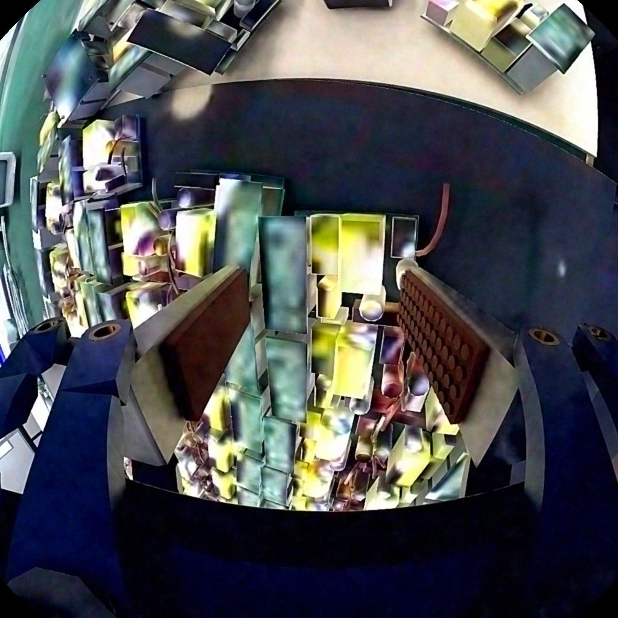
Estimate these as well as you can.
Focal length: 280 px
> What distance is the small circuit module at (x=514, y=71) from the camera at?
(A) 10cm
(B) 3cm
(C) 18cm
(D) 6cm
D
> For the small circuit board at (x=121, y=142) and the surface at (x=415, y=47), which is farther from the camera?
(A) the surface at (x=415, y=47)
(B) the small circuit board at (x=121, y=142)
B
> Depth of the surface at (x=411, y=385) from the viewer?
(A) 23cm
(B) 11cm
B
> Say which is more distant from the camera: the surface at (x=600, y=277) or the surface at (x=460, y=70).
(A) the surface at (x=460, y=70)
(B) the surface at (x=600, y=277)
B
> dist the small circuit module at (x=514, y=71) to the small circuit board at (x=121, y=142)?
(A) 18cm
(B) 9cm
A
> Distance, the surface at (x=411, y=385) to the surface at (x=600, y=277)?
(A) 10cm
(B) 18cm
(C) 58cm
(D) 32cm
D
